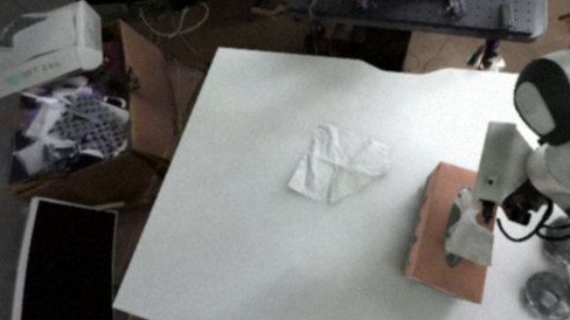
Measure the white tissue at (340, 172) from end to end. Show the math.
Real size ≈ 20.2 cm
Edges: (327, 204), (356, 134)
Size in pixels = √((356 - 327)² + (204 - 134)²) = 76 px
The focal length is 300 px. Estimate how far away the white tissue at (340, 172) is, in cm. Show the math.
Depth = focal length × real size / size in pixels = 300 × 20.2 / 76 = 79.7 cm
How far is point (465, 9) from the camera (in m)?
0.767
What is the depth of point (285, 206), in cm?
76.0
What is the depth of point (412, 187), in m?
0.727
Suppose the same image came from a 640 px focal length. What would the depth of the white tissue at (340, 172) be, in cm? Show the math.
Depth = focal length × real size / size in pixels = 640 × 20.2 / 76 = 170.1 cm
